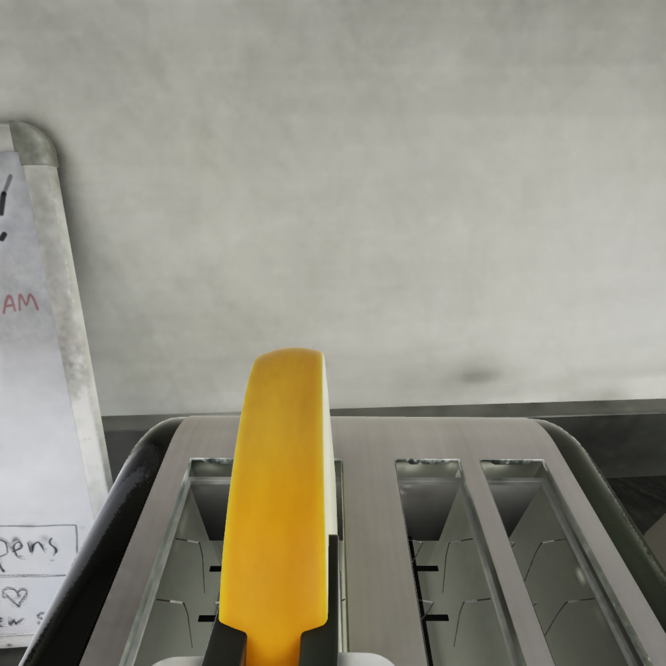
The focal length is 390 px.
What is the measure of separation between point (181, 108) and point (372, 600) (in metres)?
0.255

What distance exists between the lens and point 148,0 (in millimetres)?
180

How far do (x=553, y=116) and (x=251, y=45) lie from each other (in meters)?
0.169

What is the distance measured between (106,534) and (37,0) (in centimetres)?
24.9

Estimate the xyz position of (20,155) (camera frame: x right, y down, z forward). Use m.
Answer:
(-0.163, -0.093, 0.202)

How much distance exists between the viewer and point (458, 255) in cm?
26.9

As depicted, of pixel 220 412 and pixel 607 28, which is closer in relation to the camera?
pixel 607 28

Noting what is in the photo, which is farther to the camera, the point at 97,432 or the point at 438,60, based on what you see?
the point at 97,432

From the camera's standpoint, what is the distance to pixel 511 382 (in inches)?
13.69

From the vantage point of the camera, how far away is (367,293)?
0.927 feet

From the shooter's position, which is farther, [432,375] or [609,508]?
[432,375]

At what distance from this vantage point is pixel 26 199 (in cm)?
21.0

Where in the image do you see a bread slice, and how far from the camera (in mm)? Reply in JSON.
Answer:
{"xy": [271, 551], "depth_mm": 78}

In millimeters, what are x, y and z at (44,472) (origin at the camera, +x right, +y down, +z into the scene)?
(-189, 92, 254)

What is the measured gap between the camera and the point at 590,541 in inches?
7.11

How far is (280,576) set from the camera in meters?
0.076

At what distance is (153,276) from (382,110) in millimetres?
179

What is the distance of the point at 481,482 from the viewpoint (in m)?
0.205
